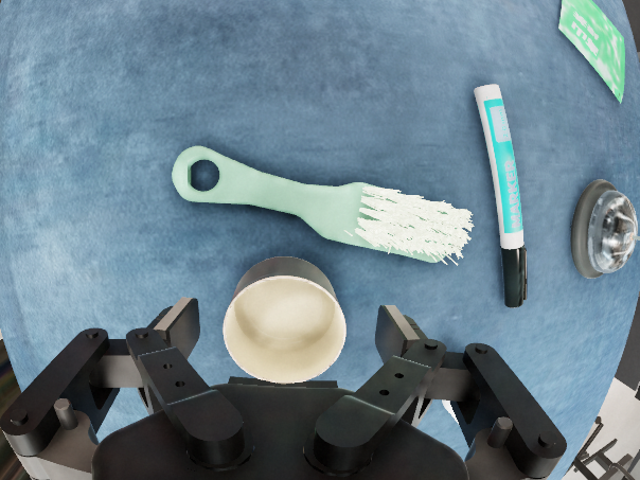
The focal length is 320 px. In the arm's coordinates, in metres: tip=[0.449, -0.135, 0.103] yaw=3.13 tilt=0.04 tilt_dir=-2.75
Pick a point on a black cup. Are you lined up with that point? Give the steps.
Black cup: at (285, 320)
Spot straight below the gripper: (287, 298)
Error right in the image ≈ -0.001 m
Error up in the image ≈ -0.014 m
Image right, in the arm's axes = (cos(yaw), sin(yaw)) = (cos(3.13), sin(3.13)) = (-1.000, 0.012)
Image up, in the arm's axes = (-sin(yaw), cos(yaw)) = (-0.012, -1.000)
Move = error right × image right + error up × image up = -0.001 × (-1.000, 0.012) + (-0.014) × (-0.012, -1.000) = (0.001, 0.014) m
New position = tip + move = (0.449, -0.135) + (0.001, 0.014) = (0.450, -0.121) m
Distance to move = √(0.001² + 0.014²) = 0.014 m
Lined up (within 0.02 m)? 0.014 < 0.02, so yes
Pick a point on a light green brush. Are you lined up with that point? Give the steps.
Light green brush: at (329, 210)
Spot straight below the gripper: (287, 298)
Error right in the image ≈ 0.019 m
Error up in the image ≈ 0.050 m
Image right, in the arm's axes = (cos(yaw), sin(yaw)) = (cos(3.13), sin(3.13)) = (-1.000, 0.012)
Image up, in the arm's axes = (-sin(yaw), cos(yaw)) = (-0.012, -1.000)
Move = error right × image right + error up × image up = 0.019 × (-1.000, 0.012) + 0.050 × (-0.012, -1.000) = (-0.020, -0.050) m
New position = tip + move = (0.449, -0.135) + (-0.020, -0.050) = (0.429, -0.185) m
Distance to move = √((-0.020)² + (-0.050)²) = 0.054 m
Lined up (within 0.02 m)? 0.054 ≥ 0.02, so no
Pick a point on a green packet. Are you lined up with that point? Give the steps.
Green packet: at (602, 34)
Spot straight below the gripper: (287, 298)
Error right in the image ≈ 0.270 m
Error up in the image ≈ 0.224 m
Image right, in the arm's axes = (cos(yaw), sin(yaw)) = (cos(3.13), sin(3.13)) = (-1.000, 0.012)
Image up, in the arm's axes = (-sin(yaw), cos(yaw)) = (-0.012, -1.000)
Move = error right × image right + error up × image up = 0.270 × (-1.000, 0.012) + 0.224 × (-0.012, -1.000) = (-0.273, -0.221) m
New position = tip + move = (0.449, -0.135) + (-0.273, -0.221) = (0.176, -0.356) m
Distance to move = √((-0.273)² + (-0.221)²) = 0.351 m
Lined up (within 0.02 m)? 0.351 ≥ 0.02, so no
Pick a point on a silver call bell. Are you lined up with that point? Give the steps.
Silver call bell: at (594, 252)
Spot straight below the gripper: (287, 298)
Error right in the image ≈ 0.226 m
Error up in the image ≈ 0.031 m
Image right, in the arm's axes = (cos(yaw), sin(yaw)) = (cos(3.13), sin(3.13)) = (-1.000, 0.012)
Image up, in the arm's axes = (-sin(yaw), cos(yaw)) = (-0.012, -1.000)
Move = error right × image right + error up × image up = 0.226 × (-1.000, 0.012) + 0.031 × (-0.012, -1.000) = (-0.226, -0.028) m
New position = tip + move = (0.449, -0.135) + (-0.226, -0.028) = (0.223, -0.163) m
Distance to move = √((-0.226)² + (-0.028)²) = 0.228 m
Lined up (within 0.02 m)? 0.228 ≥ 0.02, so no
